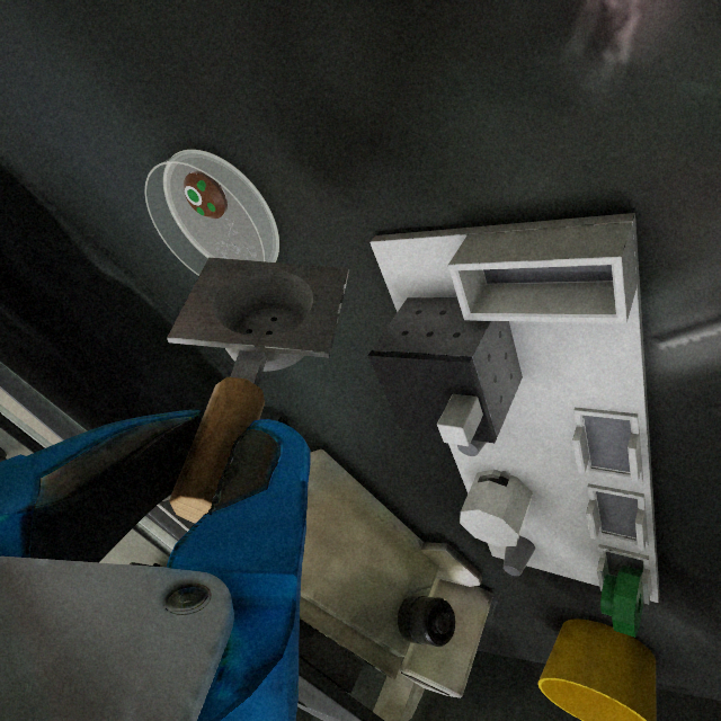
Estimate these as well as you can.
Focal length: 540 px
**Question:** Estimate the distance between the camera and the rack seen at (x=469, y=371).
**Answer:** Its depth is about 25.5 cm.

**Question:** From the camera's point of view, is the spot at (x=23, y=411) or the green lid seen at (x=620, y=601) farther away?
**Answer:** The more distant is the spot at (x=23, y=411).

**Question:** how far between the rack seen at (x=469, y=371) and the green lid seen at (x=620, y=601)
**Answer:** I'd say 23.5 cm.

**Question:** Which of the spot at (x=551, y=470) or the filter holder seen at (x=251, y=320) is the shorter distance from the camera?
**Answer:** The filter holder seen at (x=251, y=320) is closer to the camera.

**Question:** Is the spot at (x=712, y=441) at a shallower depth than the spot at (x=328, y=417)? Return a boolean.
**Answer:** True

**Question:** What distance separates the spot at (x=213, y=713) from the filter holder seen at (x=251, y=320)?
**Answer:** My estimate is 18.2 cm.

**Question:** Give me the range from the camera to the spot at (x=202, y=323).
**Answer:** Estimated at 21.4 cm.

